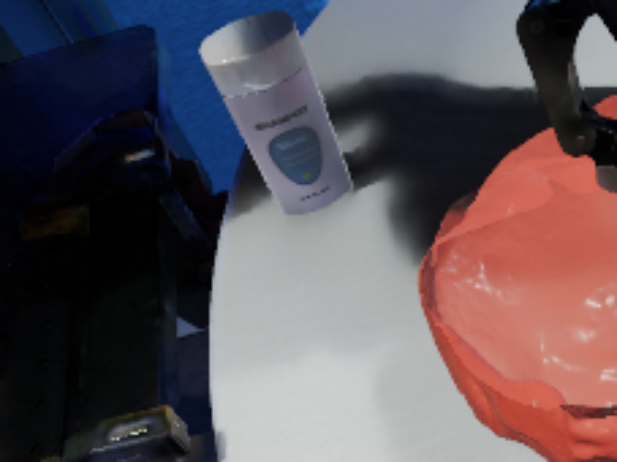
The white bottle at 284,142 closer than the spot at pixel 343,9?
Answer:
Yes.
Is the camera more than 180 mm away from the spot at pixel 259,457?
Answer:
Yes.
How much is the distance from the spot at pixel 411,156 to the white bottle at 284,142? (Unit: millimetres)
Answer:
90
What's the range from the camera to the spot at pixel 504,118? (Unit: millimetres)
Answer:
488
